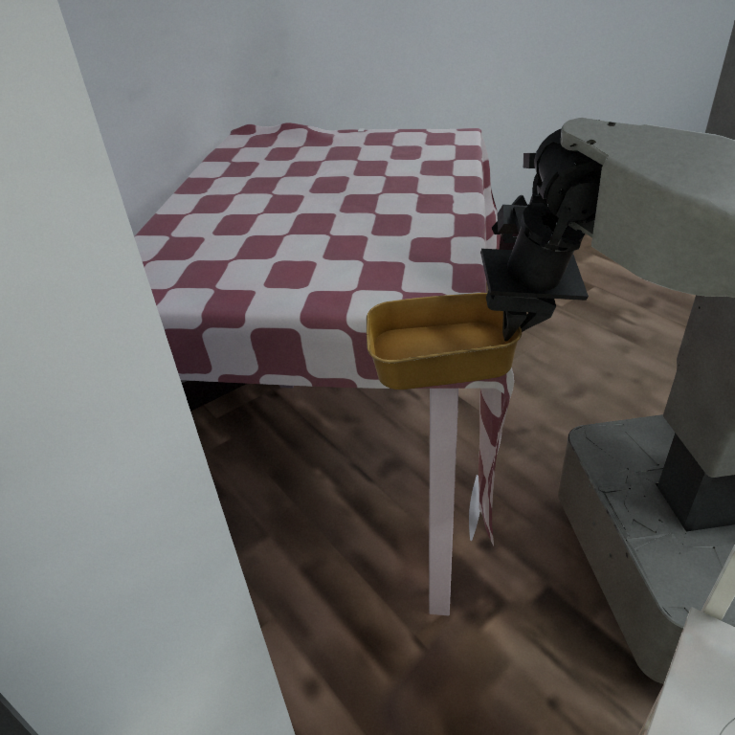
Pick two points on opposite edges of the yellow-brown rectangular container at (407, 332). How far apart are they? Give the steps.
Physical size: about 17.2 cm
Edge pixels: (367, 348), (521, 330)
Size in pixels = sqrt((521 - 367)^2 + (348 - 330)^2) = 155 px
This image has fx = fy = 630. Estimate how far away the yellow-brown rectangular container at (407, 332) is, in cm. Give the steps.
Depth = focal length * physical size / size in pixels = 630 * 17.2 / 155 = 69.9 cm
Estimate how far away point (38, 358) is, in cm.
48.8
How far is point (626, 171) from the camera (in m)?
0.486
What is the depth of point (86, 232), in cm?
46.7
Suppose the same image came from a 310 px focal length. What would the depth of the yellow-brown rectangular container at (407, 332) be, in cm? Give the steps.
Depth = focal length * physical size / size in pixels = 310 * 17.2 / 155 = 34.4 cm
